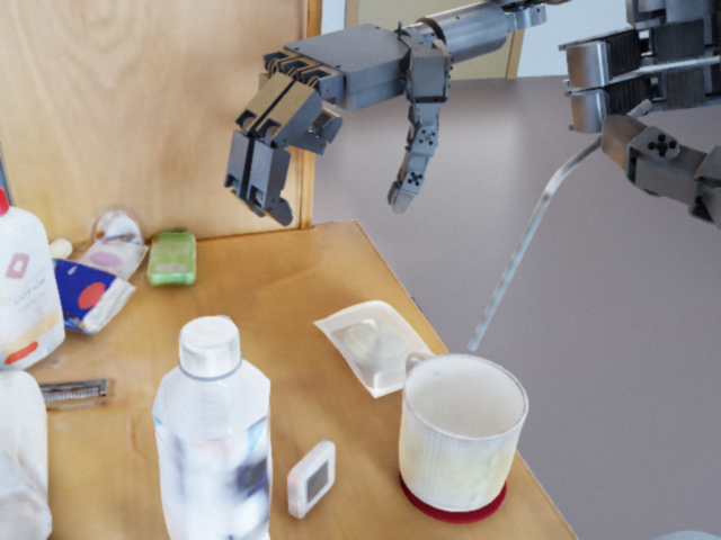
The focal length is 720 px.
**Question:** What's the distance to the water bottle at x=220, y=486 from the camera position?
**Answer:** around 0.377 m

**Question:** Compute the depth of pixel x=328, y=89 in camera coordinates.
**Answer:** around 0.585 m

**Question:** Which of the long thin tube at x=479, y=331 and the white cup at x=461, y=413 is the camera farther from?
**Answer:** the white cup

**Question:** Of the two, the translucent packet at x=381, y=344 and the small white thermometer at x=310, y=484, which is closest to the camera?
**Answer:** the small white thermometer

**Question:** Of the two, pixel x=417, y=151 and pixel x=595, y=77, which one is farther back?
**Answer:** pixel x=417, y=151

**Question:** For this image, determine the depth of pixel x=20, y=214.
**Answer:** around 0.580 m

